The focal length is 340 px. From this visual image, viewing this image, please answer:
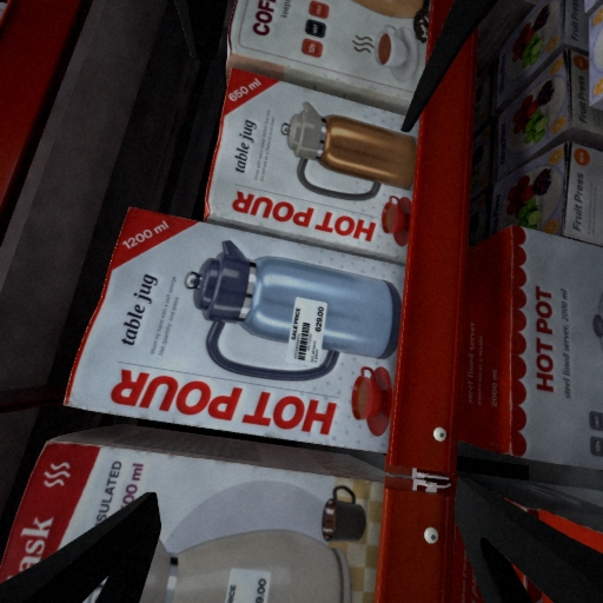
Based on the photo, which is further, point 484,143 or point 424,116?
point 484,143

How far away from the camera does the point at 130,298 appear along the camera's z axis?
0.765ft

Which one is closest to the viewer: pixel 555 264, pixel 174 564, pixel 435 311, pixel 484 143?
pixel 174 564

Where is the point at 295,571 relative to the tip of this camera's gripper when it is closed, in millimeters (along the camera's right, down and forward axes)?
(-5, 109, 109)

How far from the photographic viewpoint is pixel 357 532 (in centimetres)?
22.3

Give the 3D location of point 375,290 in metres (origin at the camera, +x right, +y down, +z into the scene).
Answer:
(0.059, -0.009, 0.268)

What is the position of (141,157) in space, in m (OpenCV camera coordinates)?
(-0.186, -0.169, 0.393)

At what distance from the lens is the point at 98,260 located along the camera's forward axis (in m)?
0.346

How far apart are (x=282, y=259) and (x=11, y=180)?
18.2cm

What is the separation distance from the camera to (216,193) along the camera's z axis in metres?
0.259

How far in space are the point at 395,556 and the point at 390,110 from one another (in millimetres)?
354

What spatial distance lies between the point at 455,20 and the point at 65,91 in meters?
0.283

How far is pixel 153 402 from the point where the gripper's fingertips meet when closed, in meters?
0.151

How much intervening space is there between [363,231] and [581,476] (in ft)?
1.494

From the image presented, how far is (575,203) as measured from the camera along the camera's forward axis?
0.349 meters

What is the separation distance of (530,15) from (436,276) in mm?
464

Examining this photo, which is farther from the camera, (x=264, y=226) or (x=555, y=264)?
(x=555, y=264)

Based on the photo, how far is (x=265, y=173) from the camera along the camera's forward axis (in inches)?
10.57

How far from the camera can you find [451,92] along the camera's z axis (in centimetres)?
30.2

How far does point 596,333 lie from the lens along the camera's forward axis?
31.7cm

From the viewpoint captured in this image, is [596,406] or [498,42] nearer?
[596,406]

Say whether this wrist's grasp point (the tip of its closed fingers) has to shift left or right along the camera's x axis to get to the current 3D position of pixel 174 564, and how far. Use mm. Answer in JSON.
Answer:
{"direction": "left", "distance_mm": 77}

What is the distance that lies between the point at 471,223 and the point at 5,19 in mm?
533

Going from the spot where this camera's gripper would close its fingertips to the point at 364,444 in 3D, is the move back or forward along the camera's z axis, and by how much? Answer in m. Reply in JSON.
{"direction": "forward", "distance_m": 0.132}

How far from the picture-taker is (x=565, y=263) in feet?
1.081

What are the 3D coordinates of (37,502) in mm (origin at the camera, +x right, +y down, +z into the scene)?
(-156, 118, 198)

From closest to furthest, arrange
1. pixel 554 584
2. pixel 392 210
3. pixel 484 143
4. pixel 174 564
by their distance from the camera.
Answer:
pixel 554 584 < pixel 174 564 < pixel 392 210 < pixel 484 143
